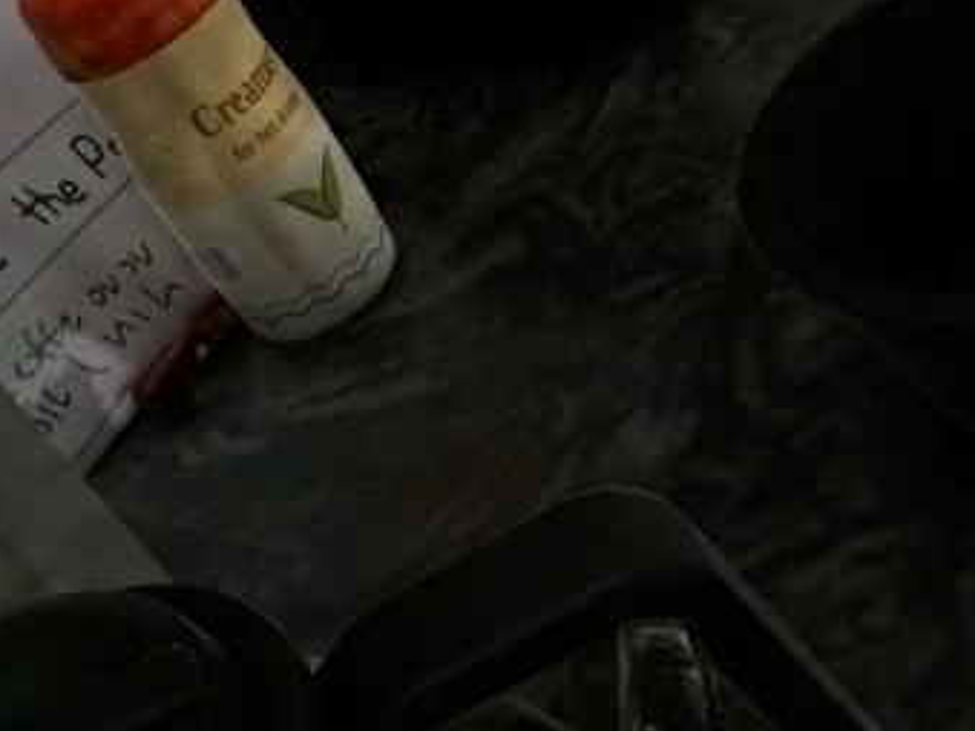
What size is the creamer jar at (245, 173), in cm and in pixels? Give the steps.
Physical size ≈ 13.4 cm
Opposite edges: (161, 49), (345, 321)
Size in pixels = √((345 - 161)² + (321 - 49)²) = 328 px
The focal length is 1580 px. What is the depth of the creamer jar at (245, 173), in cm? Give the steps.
Distance = focal length · physical size / size in pixels = 1580 · 13.4 / 328 = 64.5 cm
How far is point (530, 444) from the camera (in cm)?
54.5
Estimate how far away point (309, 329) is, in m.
0.653
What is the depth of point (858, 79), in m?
0.469
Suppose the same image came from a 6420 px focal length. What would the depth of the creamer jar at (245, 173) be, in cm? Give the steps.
Distance = focal length · physical size / size in pixels = 6420 · 13.4 / 328 = 262.3 cm
